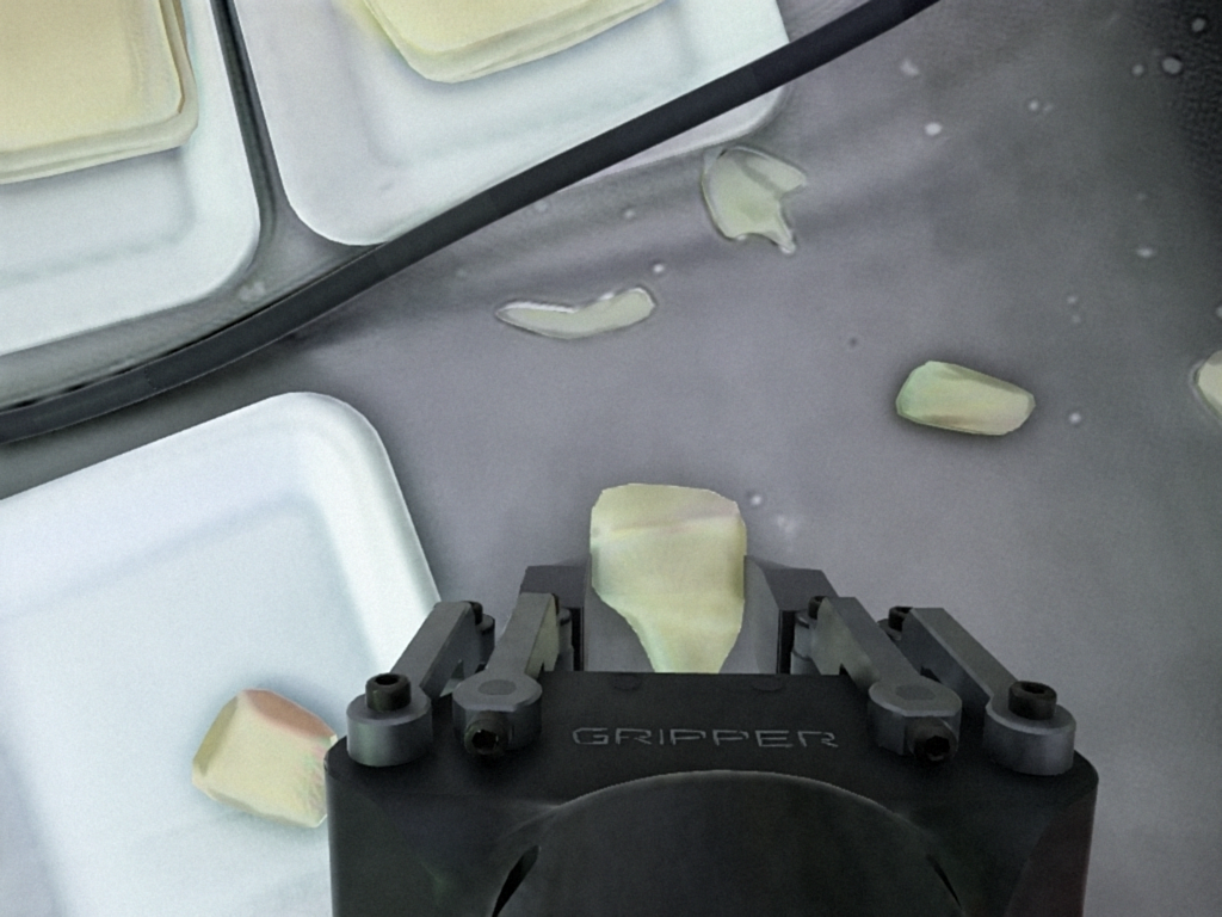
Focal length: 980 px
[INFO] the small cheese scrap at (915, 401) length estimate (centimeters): 4
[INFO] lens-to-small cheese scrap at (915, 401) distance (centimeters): 28
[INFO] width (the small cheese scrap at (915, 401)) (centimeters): 2
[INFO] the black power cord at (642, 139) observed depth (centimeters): 25
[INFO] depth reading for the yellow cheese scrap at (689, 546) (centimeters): 23
